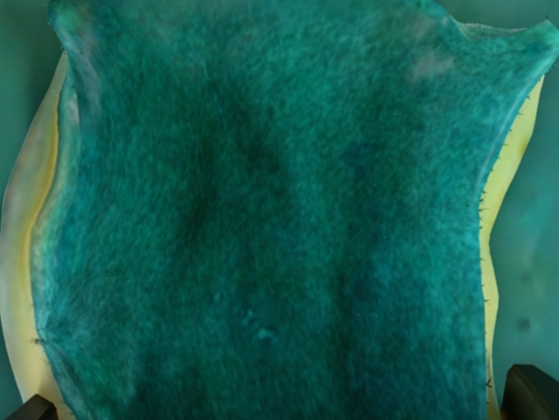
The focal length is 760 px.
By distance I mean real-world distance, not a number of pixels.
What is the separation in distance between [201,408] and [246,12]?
0.04 metres

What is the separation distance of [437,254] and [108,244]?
40mm

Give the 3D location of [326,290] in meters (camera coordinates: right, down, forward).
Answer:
(0.005, 0.009, 0.082)

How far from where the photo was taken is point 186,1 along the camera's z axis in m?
0.09

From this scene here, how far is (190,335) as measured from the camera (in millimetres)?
82

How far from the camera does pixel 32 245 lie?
0.312 ft

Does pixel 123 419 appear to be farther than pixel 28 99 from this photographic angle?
No

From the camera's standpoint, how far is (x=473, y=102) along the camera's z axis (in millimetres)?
86

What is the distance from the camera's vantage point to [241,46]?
0.09 m

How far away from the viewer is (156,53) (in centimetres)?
9.4

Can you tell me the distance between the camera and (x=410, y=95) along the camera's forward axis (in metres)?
0.09

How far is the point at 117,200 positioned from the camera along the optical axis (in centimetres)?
9.7

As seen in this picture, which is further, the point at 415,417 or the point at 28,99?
the point at 28,99

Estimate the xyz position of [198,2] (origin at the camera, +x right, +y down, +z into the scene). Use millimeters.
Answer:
(-10, -25, 90)

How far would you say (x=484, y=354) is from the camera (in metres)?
0.08

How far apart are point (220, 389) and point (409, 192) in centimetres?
3.0

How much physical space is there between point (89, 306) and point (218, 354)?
1.8 centimetres

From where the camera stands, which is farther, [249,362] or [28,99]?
[28,99]

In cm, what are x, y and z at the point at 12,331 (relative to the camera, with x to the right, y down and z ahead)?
(-3.3, 1.5, 9.4)

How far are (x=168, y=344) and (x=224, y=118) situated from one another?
2.8 cm
